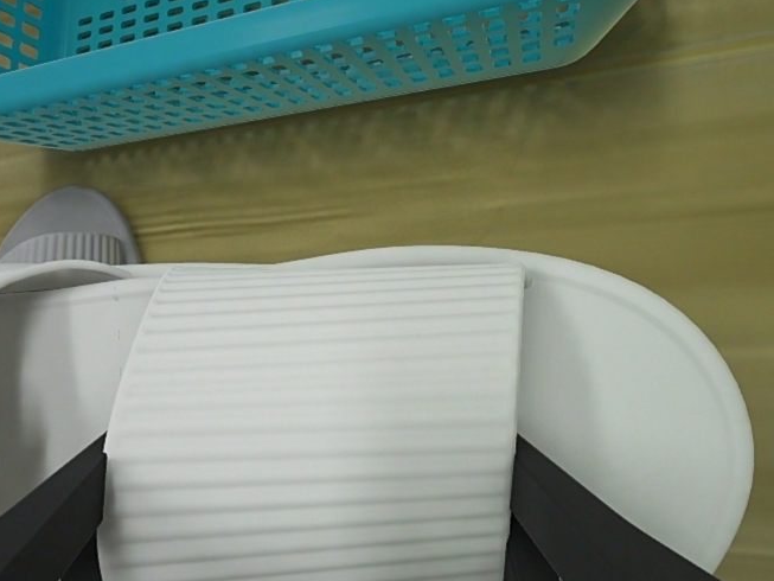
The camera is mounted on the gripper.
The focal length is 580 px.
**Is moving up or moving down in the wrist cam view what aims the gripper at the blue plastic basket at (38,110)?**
Looks like up.

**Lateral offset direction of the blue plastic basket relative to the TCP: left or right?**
Left.

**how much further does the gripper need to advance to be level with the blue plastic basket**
15.4 cm forward.

